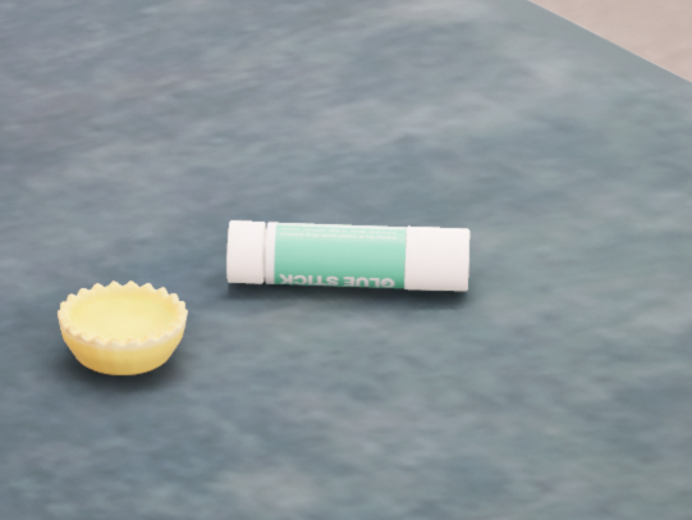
### The spot at x=650, y=356 and the yellow fluted cup @ x=113, y=318: distance?
[a] 0.13 metres
[b] 0.20 metres
b

### Of the two, the spot at x=91, y=36 and the yellow fluted cup @ x=113, y=318, which one is farther back?
[a] the yellow fluted cup @ x=113, y=318
[b] the spot at x=91, y=36
b

### For this image, determine the depth of the spot at x=650, y=356.
[a] 2.51 metres
[b] 1.19 metres
b

### Calculate the distance from the spot at x=427, y=361 to the spot at x=123, y=199.
[a] 0.13 metres
[b] 0.25 metres
[c] 0.35 metres
[d] 0.18 metres
d

### how far behind the spot at x=427, y=361, depth-wise, is the spot at x=317, y=37?
[a] 0.27 metres
[b] 0.04 metres
[c] 0.08 metres
[d] 0.14 metres
a

### what is distance of the spot at x=123, y=199 to the camera
[a] 2.82 metres
[b] 1.30 metres
b

### Which sits further from the lens, the spot at x=108, y=90 or the spot at x=288, y=336?
[a] the spot at x=288, y=336
[b] the spot at x=108, y=90
b

